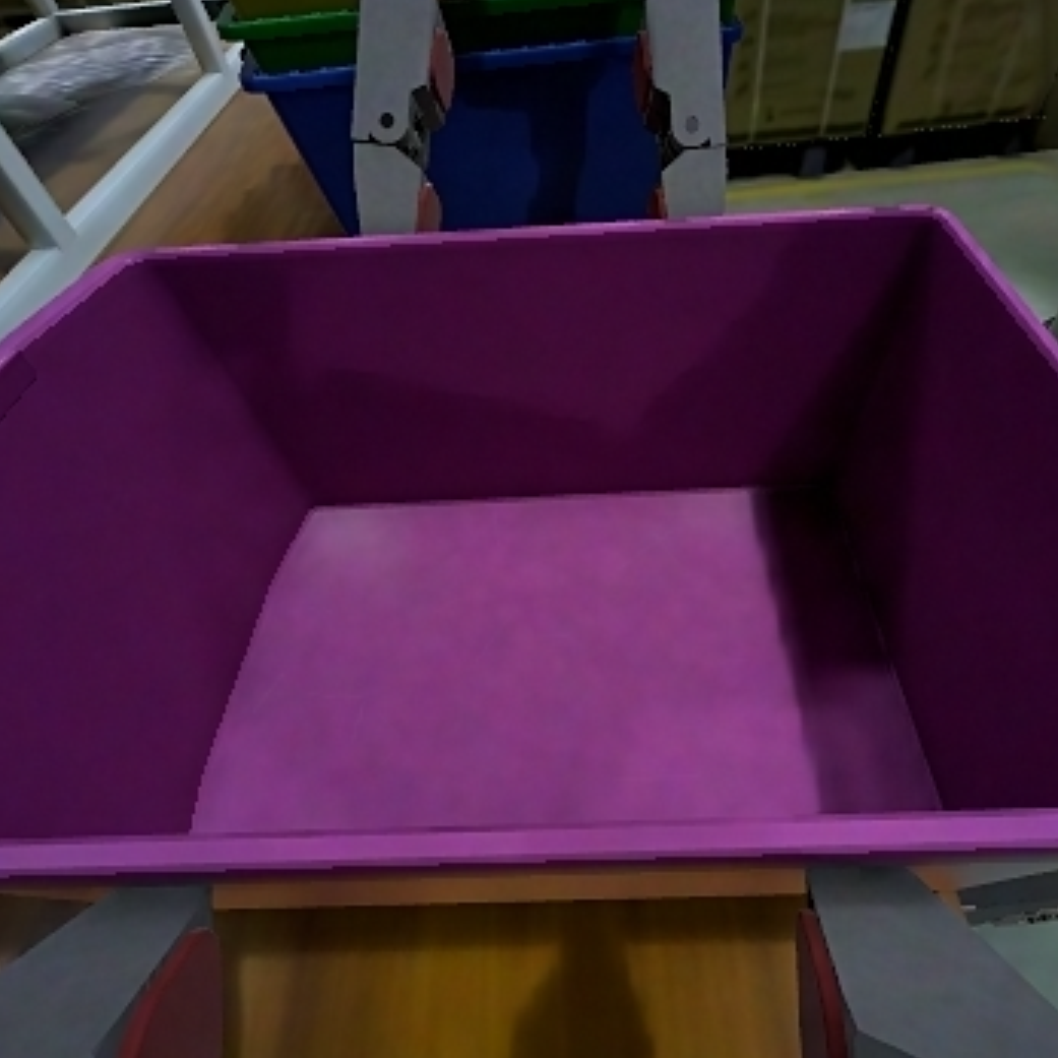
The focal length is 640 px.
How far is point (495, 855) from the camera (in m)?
0.105
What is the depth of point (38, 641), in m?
0.201
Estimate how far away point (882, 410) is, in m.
0.276
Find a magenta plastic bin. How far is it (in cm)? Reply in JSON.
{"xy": [809, 611], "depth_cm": 28.7}
